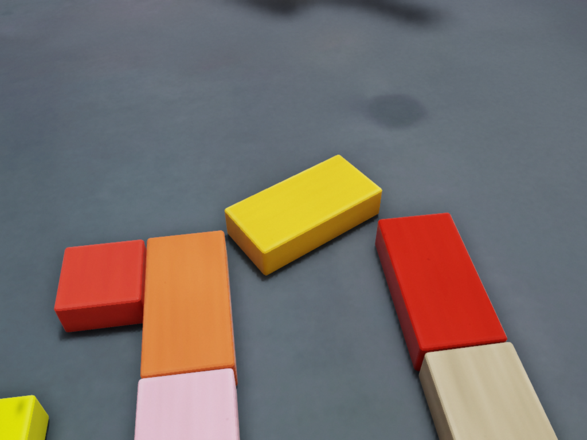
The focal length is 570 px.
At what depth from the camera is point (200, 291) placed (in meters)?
0.20

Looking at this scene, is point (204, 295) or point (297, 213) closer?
point (204, 295)

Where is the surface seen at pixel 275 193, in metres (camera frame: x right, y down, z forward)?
(-0.008, -0.011, 0.240)

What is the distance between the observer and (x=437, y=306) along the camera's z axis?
7.82 inches

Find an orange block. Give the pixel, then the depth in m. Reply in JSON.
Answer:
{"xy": [203, 311], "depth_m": 0.198}

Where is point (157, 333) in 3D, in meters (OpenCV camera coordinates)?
(-0.046, 0.038, 0.192)

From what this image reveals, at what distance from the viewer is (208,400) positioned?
17.4 cm

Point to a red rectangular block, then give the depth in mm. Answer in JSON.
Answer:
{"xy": [422, 269], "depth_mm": 210}

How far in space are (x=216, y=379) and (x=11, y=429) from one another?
2.42 inches

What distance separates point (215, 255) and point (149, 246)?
0.086 feet

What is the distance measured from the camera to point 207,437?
166mm

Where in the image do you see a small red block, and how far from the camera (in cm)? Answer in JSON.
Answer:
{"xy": [87, 300], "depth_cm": 20.1}

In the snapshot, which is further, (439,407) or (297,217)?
(297,217)

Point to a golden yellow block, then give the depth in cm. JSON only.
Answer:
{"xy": [280, 217], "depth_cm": 22.9}

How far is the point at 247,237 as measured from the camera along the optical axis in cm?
22.4

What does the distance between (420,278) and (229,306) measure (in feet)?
0.23

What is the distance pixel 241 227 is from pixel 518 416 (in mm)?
119

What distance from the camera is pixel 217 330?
192 mm

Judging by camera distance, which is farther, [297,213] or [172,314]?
[297,213]

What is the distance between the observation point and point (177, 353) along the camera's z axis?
18.6 centimetres

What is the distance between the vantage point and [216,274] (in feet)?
0.69
